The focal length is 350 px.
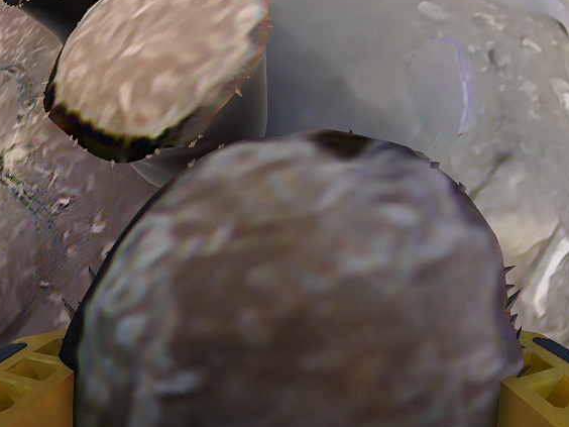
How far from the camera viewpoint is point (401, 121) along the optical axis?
0.744ft

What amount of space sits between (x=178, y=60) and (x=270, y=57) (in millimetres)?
142

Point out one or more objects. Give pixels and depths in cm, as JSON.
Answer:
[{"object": "short black cylinder", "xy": [306, 283], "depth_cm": 5.8}]

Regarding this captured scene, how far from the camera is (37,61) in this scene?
0.230m

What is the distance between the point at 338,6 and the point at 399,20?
0.166 ft

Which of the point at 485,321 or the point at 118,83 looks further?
the point at 118,83

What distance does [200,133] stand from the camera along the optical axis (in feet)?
0.338

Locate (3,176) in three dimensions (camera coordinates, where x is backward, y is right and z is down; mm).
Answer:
(-206, -218, -32)

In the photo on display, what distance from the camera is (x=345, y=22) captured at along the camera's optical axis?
0.237m

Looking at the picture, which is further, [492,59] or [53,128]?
[492,59]

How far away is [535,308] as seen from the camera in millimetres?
180

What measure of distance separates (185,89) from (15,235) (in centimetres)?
19.5

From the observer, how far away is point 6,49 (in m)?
0.234

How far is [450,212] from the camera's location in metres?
0.064

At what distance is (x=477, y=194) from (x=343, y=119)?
0.335ft

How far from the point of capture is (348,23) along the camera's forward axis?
0.777 feet

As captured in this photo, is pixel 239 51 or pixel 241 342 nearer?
pixel 241 342

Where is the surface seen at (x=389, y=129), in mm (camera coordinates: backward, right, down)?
(-225, 72, -57)
